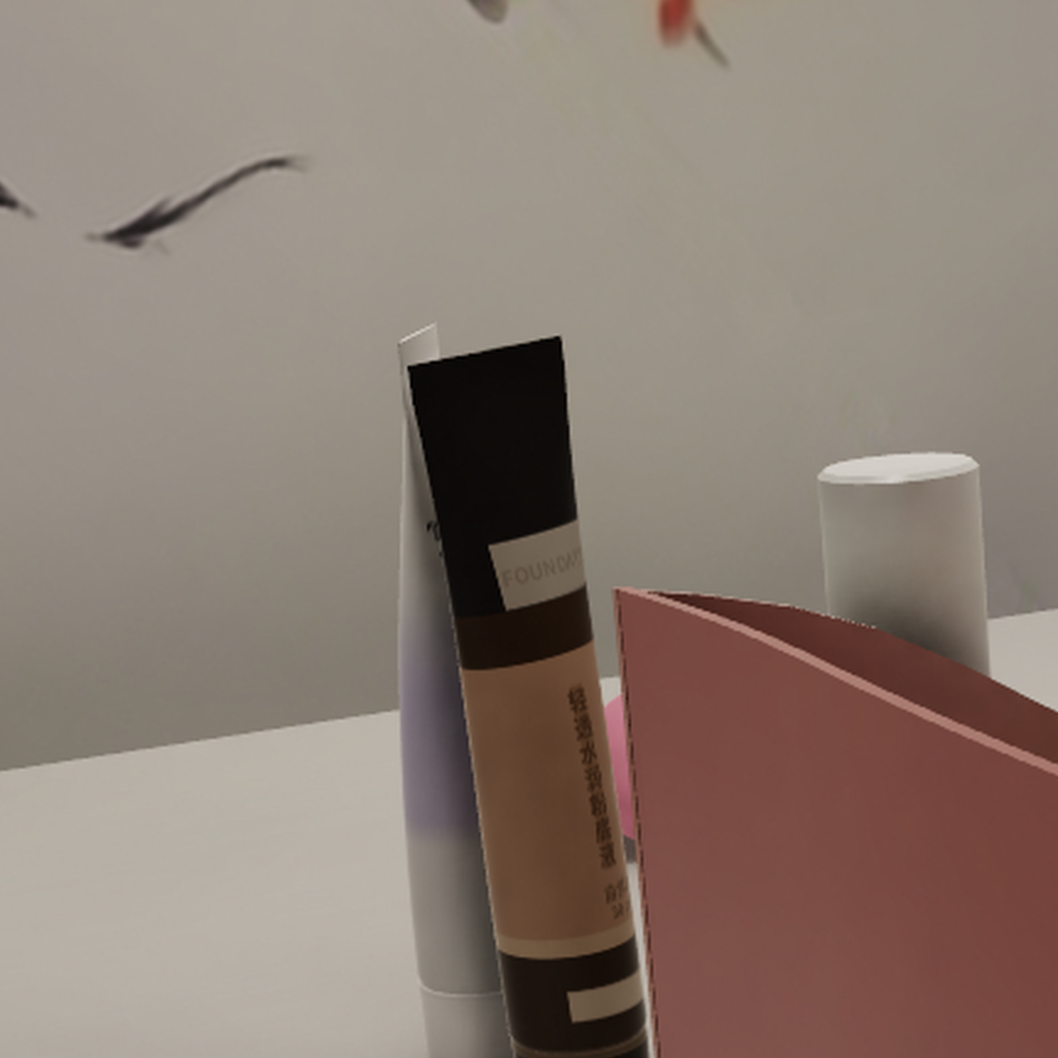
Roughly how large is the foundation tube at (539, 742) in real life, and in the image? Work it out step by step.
Physical span ≈ 12.3 cm
Edge pixels: (483, 351), (584, 1052)
Apparent span = √((584 − 483)² + (1052 − 351)²) = 708 px
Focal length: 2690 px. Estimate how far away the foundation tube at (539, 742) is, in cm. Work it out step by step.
Depth = focal length × physical span / apparent span = 2690 × 12.3 / 708 = 46.7 cm
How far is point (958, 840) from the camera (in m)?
0.28
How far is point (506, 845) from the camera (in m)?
0.47
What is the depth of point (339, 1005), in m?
0.57
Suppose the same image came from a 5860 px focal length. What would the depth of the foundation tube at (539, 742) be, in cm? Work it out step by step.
Depth = focal length × physical span / apparent span = 5860 × 12.3 / 708 = 101.8 cm
